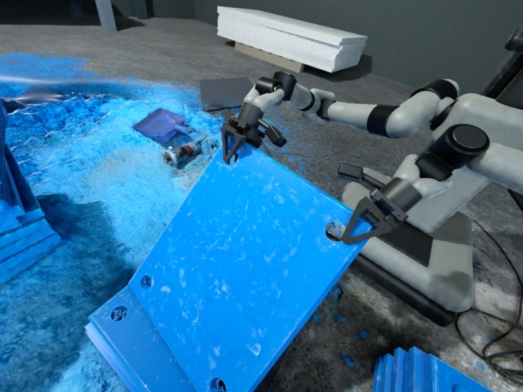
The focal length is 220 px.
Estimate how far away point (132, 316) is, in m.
0.564
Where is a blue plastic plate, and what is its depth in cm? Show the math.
Position in the image: (225, 259)
Edges: (172, 353), (304, 179)
Size in pixels = √((304 - 172)² + (353 - 179)²) = 218 px
True size ≈ 48.6 cm
Depth = focal length × true size / size in pixels = 220 × 48.6 / 218 = 49.0 cm
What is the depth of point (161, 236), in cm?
58.2
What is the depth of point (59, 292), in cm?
64.3
